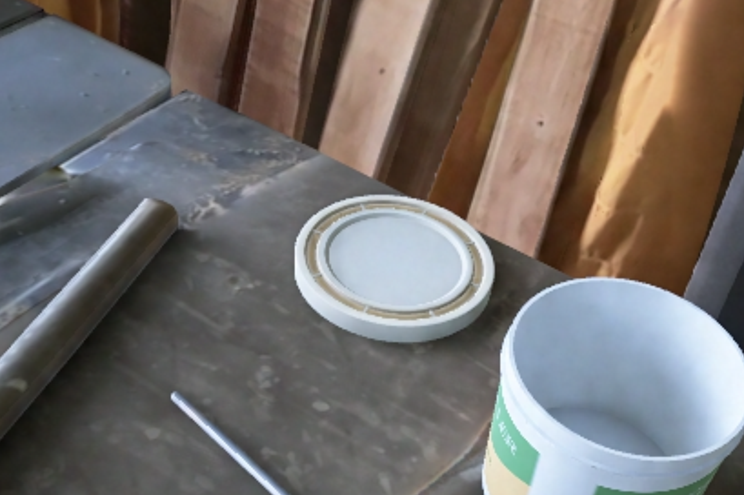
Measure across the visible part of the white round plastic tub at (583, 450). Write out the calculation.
True size: about 9.9 cm
Edges: (502, 374), (710, 479)
Size in the image = sqrt((710 - 502)^2 + (479 - 374)^2) = 233 px
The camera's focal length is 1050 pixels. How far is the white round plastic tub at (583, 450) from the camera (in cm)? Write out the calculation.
Distance from the camera = focal length * true size / size in the image = 1050 * 9.9 / 233 = 44.6 cm
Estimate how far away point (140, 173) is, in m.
0.62
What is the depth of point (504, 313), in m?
0.59
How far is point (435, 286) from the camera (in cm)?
58.4
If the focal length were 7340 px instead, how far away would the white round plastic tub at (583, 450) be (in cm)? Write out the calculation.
Distance from the camera = focal length * true size / size in the image = 7340 * 9.9 / 233 = 311.9 cm
